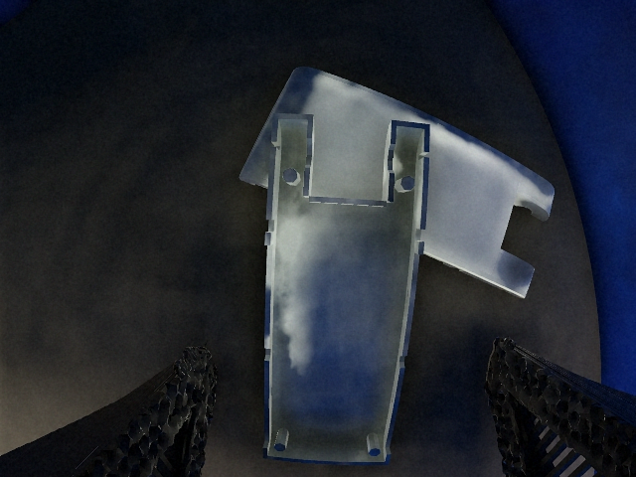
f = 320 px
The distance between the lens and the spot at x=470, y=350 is 9.9cm.
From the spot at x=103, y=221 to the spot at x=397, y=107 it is 10.7cm.
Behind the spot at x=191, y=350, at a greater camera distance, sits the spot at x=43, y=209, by 2.2cm.
